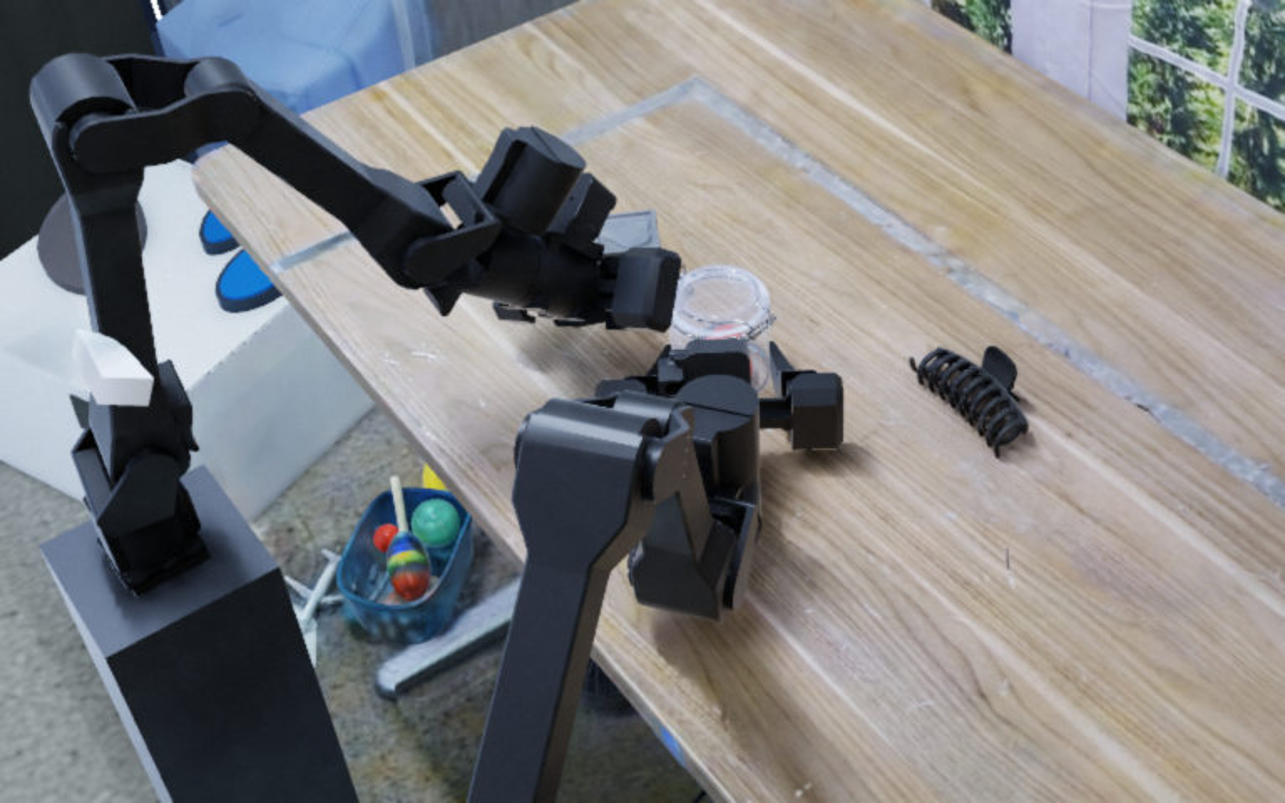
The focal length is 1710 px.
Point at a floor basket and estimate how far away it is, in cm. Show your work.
Position in the image: (424, 576)
Endpoints: (371, 633), (443, 490)
Span in pixels = √((443 − 371)² + (633 − 490)²) = 160 px
Physical span ≈ 22.3 cm
Depth = focal length × physical span / span in pixels = 1710 × 22.3 / 160 = 238.3 cm
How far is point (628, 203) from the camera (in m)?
1.58
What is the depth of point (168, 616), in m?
1.25
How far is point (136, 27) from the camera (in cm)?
284.2
